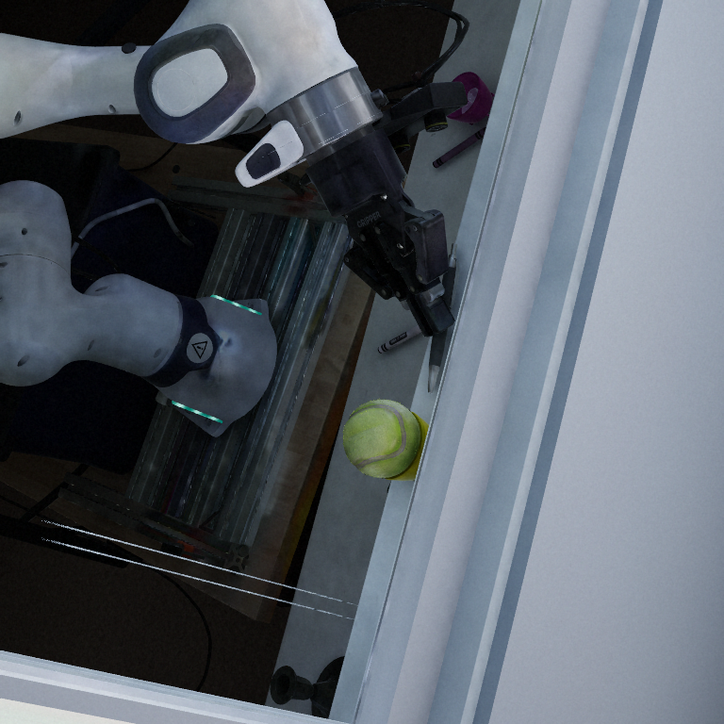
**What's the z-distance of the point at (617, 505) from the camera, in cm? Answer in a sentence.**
The depth of the point at (617, 505) is 125 cm.

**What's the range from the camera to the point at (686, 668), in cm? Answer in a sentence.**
The camera is separated from the point at (686, 668) by 133 cm.

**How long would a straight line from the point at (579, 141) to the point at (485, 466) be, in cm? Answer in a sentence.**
The distance from the point at (579, 141) to the point at (485, 466) is 28 cm.

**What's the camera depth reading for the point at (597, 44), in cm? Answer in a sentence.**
Along the camera's viewing axis, the point at (597, 44) is 129 cm out.

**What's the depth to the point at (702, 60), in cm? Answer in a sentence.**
From where the picture was taken, the point at (702, 60) is about 130 cm away.

